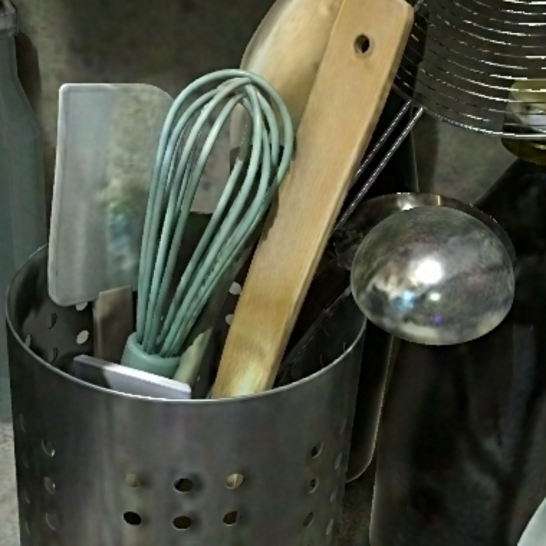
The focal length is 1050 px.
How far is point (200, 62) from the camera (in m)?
0.513
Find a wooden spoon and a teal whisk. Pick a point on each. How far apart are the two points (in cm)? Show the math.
Wooden spoon: at (243, 367), depth ≈ 37.7 cm
Teal whisk: at (165, 344), depth ≈ 38.8 cm
Difference across the image ≈ 3.1 cm
Depth difference = 38.8 - 37.7 = 1.1 cm
Straight-line distance = √(difference across the image² + depth difference²) = √(3.1² + 1.1²) = 3.3 cm
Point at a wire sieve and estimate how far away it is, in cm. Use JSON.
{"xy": [503, 134], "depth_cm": 39.2}
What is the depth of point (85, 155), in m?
0.361
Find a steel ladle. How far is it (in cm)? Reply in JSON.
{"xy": [403, 270], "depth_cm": 34.6}
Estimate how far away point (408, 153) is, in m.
0.474
